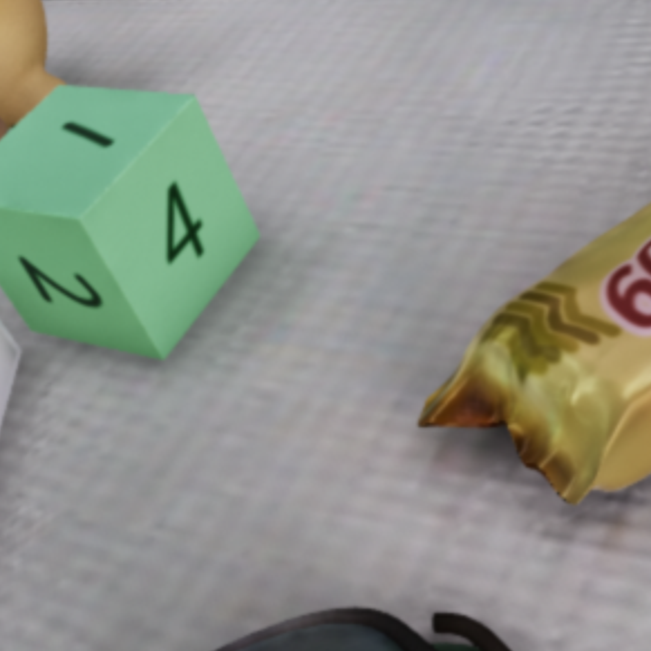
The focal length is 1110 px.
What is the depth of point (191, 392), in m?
0.37
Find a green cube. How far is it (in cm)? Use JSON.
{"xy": [101, 211], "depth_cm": 34.8}
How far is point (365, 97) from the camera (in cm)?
47.6
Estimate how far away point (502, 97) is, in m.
0.45
